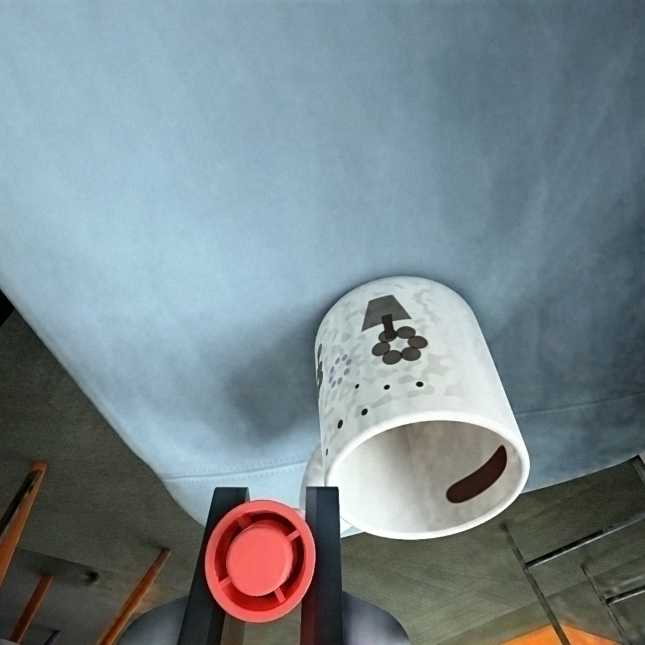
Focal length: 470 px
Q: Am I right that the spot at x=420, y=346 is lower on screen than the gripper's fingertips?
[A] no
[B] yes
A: [A] no
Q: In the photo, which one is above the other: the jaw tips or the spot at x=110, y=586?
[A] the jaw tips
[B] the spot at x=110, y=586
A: [A] the jaw tips
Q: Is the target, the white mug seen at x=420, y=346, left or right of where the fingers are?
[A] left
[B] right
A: [B] right
